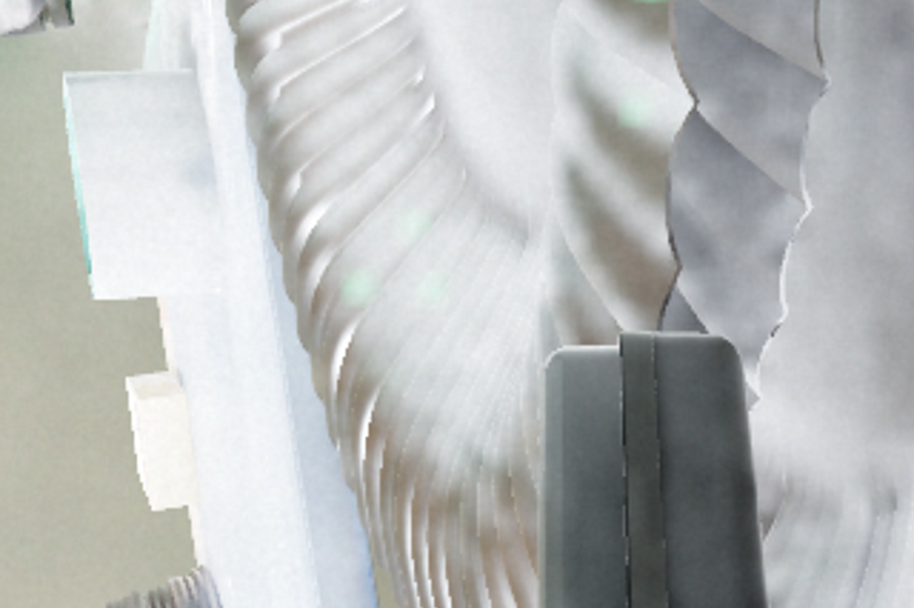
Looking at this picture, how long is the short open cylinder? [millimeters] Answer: 77
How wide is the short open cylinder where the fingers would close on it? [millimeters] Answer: 45
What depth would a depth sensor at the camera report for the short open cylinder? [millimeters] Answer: 476
